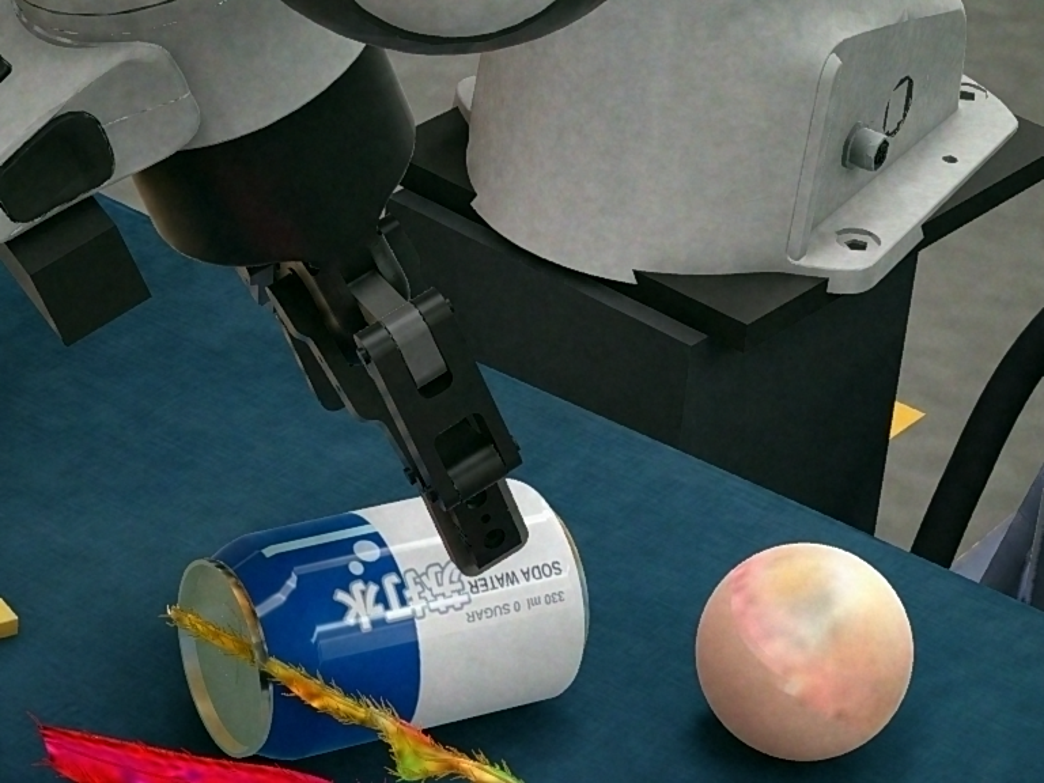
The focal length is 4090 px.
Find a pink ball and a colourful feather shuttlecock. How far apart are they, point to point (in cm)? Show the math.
Pink ball: at (780, 670), depth ≈ 116.5 cm
Colourful feather shuttlecock: at (407, 753), depth ≈ 111.1 cm
Offset across the image ≈ 10.7 cm
Depth offset = 116.5 − 111.1 = 5.4 cm
Distance = √(offset across the image² + depth offset²) = √(10.7² + 5.4²) = 12.0 cm
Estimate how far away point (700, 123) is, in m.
1.40
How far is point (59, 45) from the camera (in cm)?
101.6
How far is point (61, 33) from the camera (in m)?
1.01
